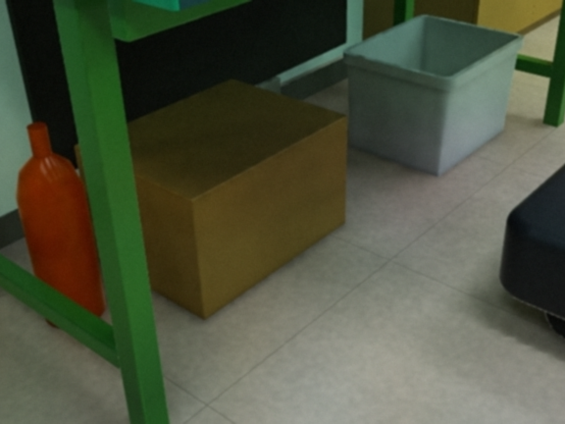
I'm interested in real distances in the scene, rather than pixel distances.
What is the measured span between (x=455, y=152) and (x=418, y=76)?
0.920 feet

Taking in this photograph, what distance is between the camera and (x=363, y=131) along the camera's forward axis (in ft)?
7.425

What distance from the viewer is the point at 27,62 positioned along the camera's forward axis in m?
1.705

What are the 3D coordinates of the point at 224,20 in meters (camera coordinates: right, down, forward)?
(-0.162, -0.534, 2.145)

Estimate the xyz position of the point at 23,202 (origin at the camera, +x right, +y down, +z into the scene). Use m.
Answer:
(-0.499, -0.018, 1.487)

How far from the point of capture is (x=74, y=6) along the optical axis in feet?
3.091

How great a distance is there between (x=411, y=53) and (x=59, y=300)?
1476mm

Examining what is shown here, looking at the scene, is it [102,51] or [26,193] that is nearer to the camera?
[102,51]

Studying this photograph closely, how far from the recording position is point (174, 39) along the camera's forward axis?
79.62 inches

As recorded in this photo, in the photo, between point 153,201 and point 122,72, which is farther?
point 122,72

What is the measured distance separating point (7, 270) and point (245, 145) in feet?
1.809

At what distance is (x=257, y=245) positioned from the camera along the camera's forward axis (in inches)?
66.89

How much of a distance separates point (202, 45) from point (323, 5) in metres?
0.550

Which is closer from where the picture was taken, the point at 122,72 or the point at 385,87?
the point at 122,72

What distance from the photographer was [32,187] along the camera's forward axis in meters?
1.470

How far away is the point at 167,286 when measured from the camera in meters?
1.685

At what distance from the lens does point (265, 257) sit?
5.698ft
